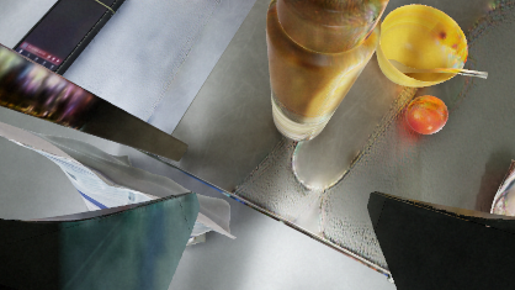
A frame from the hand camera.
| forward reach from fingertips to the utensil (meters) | 0.18 |
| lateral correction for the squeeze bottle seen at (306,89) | right |
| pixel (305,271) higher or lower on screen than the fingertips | lower |
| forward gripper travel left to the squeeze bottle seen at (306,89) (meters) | 0.06 |
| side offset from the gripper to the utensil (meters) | right by 0.22 |
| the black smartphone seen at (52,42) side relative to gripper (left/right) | left |
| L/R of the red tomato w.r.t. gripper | right |
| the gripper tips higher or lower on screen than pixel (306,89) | lower |
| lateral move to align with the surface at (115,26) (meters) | left by 0.27 |
